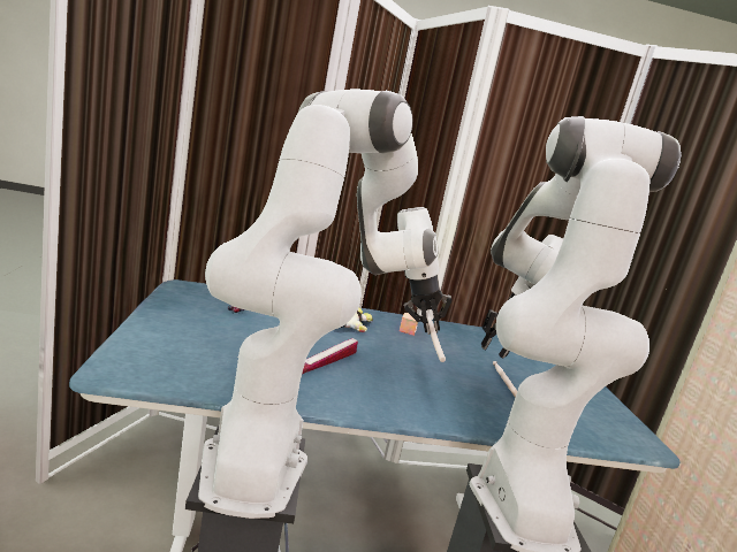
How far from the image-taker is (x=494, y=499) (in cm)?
93.0

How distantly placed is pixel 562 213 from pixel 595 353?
34.7 cm

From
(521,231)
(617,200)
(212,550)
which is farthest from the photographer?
(521,231)

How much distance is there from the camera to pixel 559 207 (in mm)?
1063

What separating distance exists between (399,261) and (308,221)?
0.43 meters

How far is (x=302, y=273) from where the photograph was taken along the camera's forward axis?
2.603 ft

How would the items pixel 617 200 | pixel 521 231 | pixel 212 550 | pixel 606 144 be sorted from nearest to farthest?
pixel 617 200, pixel 606 144, pixel 212 550, pixel 521 231

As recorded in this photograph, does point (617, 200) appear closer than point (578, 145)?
Yes

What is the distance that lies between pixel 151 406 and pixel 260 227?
532mm

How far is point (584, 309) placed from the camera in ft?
2.82

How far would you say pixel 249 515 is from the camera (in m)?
0.79

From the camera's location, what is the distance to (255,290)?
79.4 cm

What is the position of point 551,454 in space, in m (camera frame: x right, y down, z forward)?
(0.318, 0.312, 0.895)

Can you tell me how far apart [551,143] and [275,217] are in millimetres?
496

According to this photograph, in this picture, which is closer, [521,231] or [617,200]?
[617,200]

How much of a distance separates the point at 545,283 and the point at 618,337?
0.14 m

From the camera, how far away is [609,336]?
83.5 centimetres

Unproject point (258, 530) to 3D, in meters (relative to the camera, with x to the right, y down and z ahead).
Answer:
(-0.194, 0.449, 0.903)

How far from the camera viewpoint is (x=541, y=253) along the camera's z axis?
121.2cm

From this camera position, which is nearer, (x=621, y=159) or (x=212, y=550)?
(x=621, y=159)

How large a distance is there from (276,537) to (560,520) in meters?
0.49

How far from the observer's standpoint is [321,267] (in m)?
0.80

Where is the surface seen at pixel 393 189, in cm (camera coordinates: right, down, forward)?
(5.1, -17.9, 105.4)
